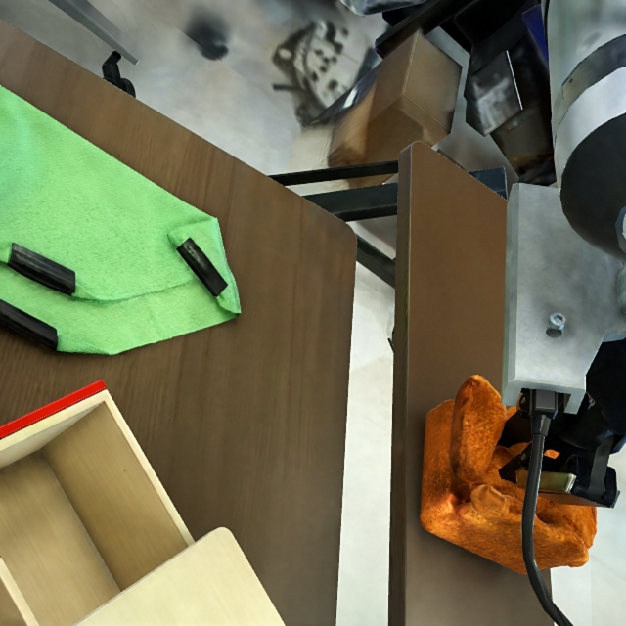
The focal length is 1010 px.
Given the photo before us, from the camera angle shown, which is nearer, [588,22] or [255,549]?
[588,22]

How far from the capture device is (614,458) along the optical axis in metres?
2.393

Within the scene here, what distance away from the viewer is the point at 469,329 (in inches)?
31.25

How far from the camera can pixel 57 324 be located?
0.698 meters

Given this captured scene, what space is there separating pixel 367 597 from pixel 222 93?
1029 mm

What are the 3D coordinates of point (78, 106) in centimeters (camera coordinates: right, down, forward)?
(-18.6, -16.4, 80.1)

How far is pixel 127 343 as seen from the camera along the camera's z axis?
72.9 cm

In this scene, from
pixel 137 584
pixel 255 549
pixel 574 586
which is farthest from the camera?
pixel 574 586

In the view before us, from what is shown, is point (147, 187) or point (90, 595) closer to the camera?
point (90, 595)

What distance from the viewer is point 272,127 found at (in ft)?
6.924

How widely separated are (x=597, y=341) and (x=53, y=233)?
0.408 m

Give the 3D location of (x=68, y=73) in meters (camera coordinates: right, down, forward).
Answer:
(-0.196, -0.192, 0.809)

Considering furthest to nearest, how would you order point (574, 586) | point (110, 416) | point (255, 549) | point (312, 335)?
point (574, 586), point (312, 335), point (255, 549), point (110, 416)

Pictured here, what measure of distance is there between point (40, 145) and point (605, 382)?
1.472 ft

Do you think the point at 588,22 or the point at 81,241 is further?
the point at 81,241

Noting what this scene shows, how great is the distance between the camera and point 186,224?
2.680ft

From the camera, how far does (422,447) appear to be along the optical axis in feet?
2.285

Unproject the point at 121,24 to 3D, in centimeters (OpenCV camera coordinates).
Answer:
(-37.0, -55.8, 195.2)

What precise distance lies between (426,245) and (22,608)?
1.429ft

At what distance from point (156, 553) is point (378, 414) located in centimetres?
135.9

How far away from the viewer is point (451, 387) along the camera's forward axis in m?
0.747

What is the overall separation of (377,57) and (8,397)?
1.997 metres

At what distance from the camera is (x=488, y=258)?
2.811 feet
